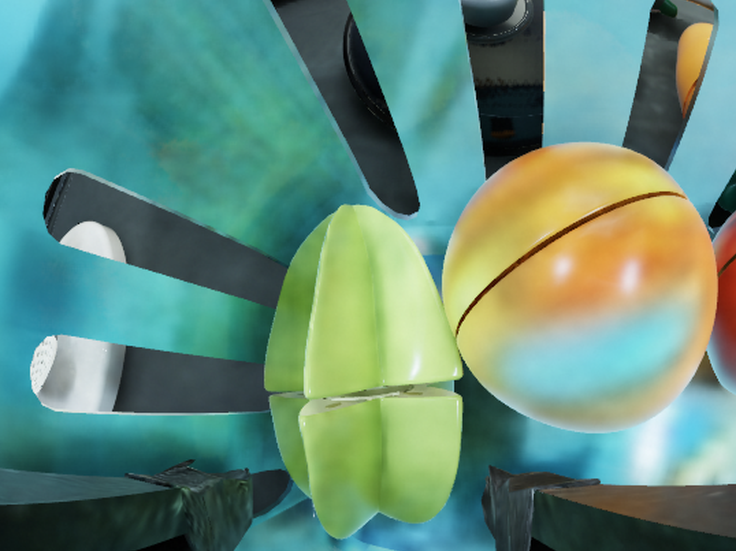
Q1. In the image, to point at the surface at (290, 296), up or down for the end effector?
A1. Up

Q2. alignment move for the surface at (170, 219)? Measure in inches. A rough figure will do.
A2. Left by 4 inches, then up by 3 inches

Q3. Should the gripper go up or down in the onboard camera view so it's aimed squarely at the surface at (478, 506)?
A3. Down

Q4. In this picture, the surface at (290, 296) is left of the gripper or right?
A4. Left

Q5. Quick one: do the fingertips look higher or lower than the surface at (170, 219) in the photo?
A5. Lower

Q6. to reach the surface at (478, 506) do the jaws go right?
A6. Yes

